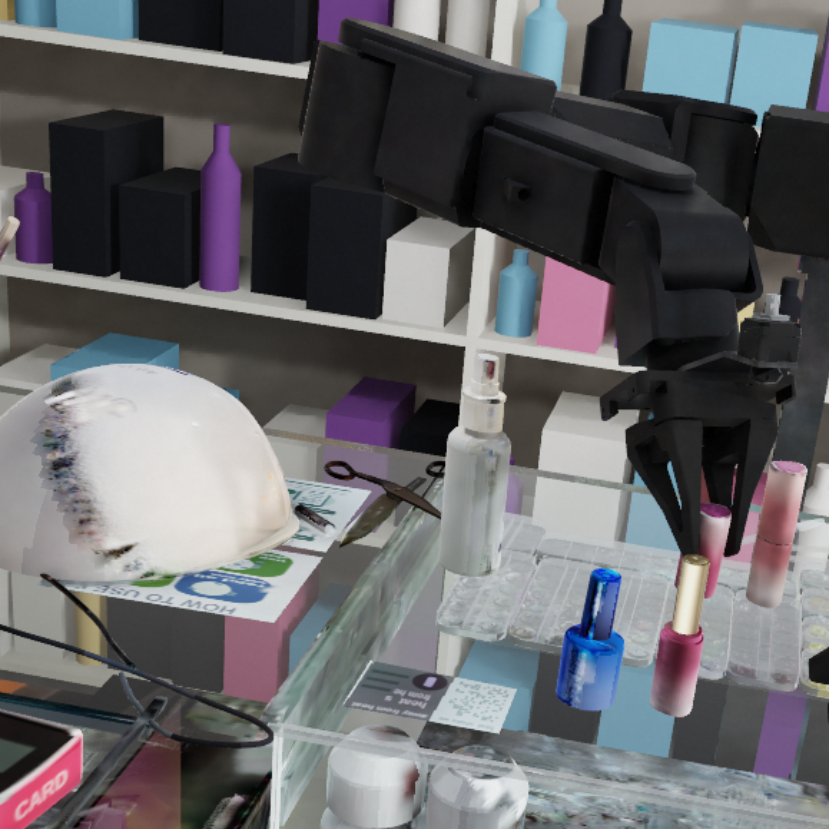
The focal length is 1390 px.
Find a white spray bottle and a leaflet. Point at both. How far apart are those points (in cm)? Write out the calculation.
White spray bottle: pixel (466, 467), depth ≈ 90.9 cm
Leaflet: pixel (251, 590), depth ≈ 88.7 cm
Offset across the image ≈ 15.7 cm
Depth offset = 90.9 - 88.7 = 2.2 cm
Distance = √(offset across the image² + depth offset²) = √(15.7² + 2.2²) = 15.9 cm
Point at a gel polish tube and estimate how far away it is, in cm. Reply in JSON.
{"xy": [769, 567], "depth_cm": 94.1}
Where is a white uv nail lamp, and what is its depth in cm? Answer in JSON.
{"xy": [80, 448], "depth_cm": 87.2}
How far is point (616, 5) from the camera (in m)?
2.144
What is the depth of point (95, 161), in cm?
231.0
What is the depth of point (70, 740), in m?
0.658
